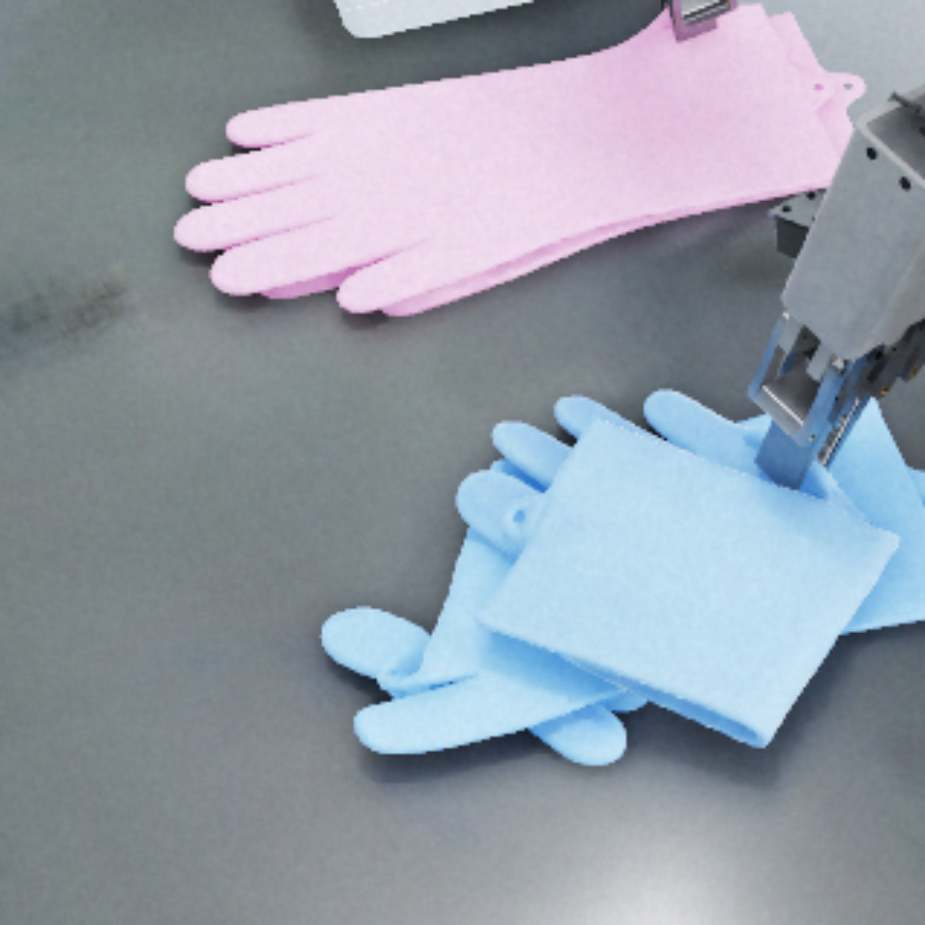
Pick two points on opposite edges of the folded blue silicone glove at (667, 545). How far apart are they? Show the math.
Physical span ≈ 17.1 cm
Edge pixels: (493, 469), (846, 624)
Apparent span = sqrt((846 - 493)^2 + (624 - 469)^2) = 386 px
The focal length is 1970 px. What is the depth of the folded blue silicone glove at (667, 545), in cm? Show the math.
Depth = focal length * physical span / apparent span = 1970 * 17.1 / 386 = 87.3 cm
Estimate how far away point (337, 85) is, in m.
1.05
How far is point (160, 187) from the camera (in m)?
1.00
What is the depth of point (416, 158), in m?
1.00
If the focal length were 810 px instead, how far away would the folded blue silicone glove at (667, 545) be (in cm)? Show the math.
Depth = focal length * physical span / apparent span = 810 * 17.1 / 386 = 35.9 cm
